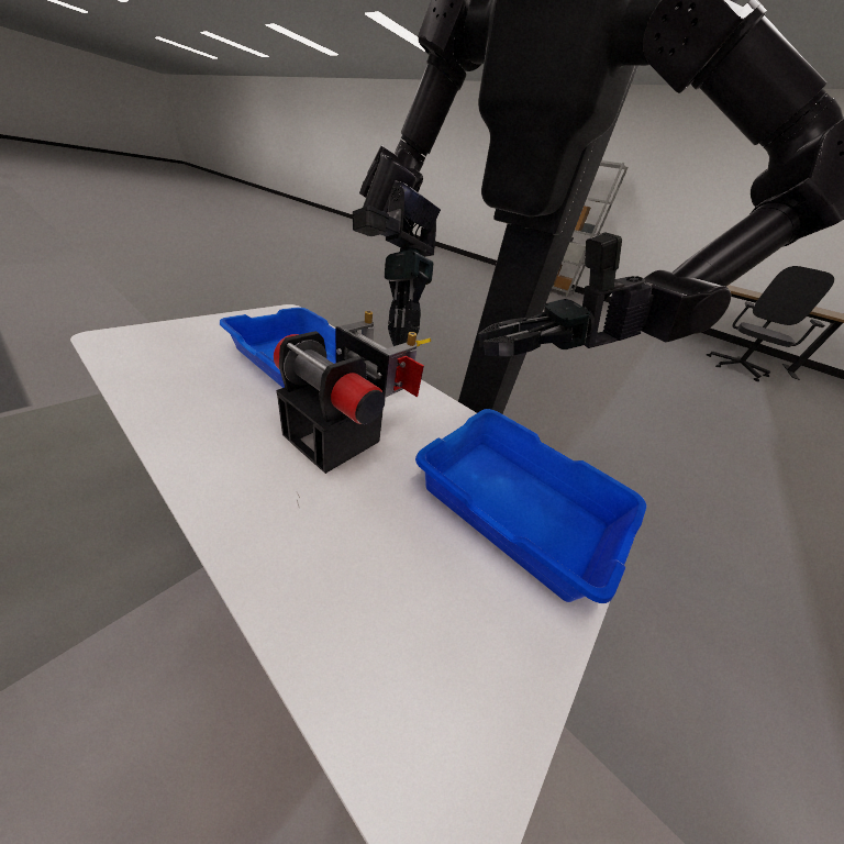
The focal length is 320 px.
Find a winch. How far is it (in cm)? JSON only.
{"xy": [324, 398], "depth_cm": 46.8}
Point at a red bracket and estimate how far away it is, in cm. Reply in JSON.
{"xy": [413, 371], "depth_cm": 55.4}
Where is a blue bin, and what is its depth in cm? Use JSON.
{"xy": [568, 525], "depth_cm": 54.6}
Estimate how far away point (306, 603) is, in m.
0.388
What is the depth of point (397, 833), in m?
0.264
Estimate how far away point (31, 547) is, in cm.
106.2
